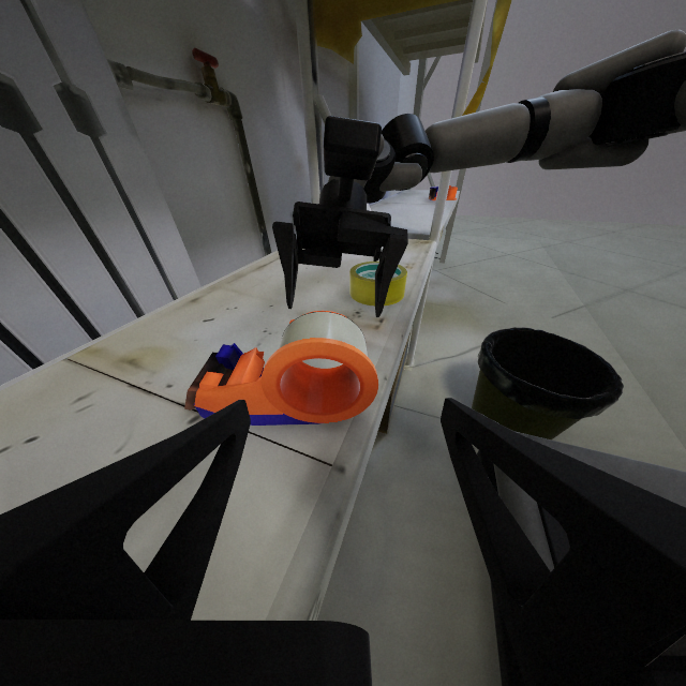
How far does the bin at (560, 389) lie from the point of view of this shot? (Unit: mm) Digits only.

688

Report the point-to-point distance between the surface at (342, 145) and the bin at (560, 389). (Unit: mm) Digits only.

849

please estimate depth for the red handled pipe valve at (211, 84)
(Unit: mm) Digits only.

525

